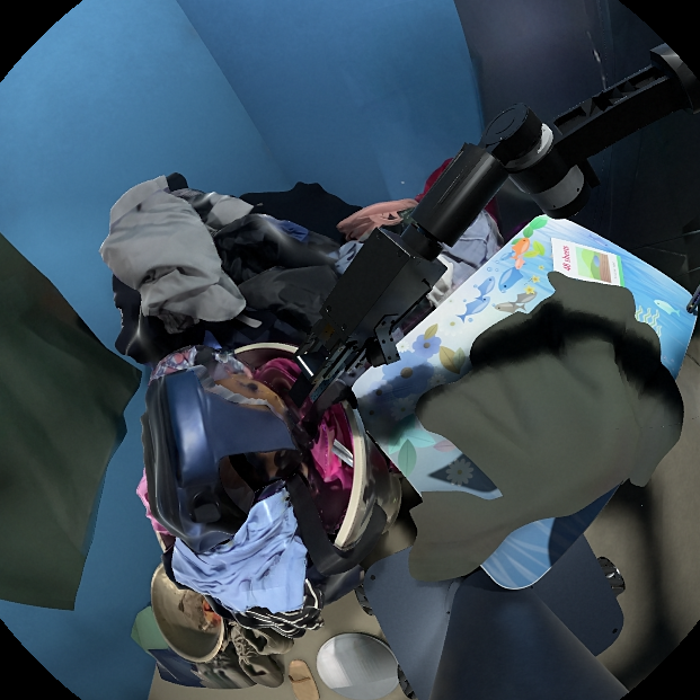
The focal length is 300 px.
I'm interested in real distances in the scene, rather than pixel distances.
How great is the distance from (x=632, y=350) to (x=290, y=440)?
46.8 cm

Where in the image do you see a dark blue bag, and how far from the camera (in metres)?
(194, 449), 0.244 metres

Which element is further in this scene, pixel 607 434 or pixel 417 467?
pixel 417 467

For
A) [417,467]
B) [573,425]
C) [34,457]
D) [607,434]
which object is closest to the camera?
[607,434]

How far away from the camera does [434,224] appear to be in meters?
0.22

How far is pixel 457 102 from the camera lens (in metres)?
0.70

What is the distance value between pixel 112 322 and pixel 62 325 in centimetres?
18.0

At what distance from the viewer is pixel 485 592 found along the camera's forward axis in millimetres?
305

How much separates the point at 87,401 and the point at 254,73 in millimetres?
1233

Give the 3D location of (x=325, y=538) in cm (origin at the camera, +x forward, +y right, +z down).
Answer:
(33.5, -3.2, 23.9)

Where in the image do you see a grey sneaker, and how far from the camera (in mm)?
[262, 664], 566 mm

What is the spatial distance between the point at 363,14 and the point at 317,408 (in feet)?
3.57

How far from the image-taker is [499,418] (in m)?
0.34

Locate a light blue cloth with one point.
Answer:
(226, 579)

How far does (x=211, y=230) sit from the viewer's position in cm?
55.4

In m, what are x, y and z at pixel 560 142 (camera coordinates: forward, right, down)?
(0.158, 0.165, -0.163)

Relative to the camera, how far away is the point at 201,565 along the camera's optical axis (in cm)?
31.1

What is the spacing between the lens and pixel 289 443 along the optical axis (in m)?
0.36

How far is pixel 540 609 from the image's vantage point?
0.20m

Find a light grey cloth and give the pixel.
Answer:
(159,221)

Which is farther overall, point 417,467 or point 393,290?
point 417,467
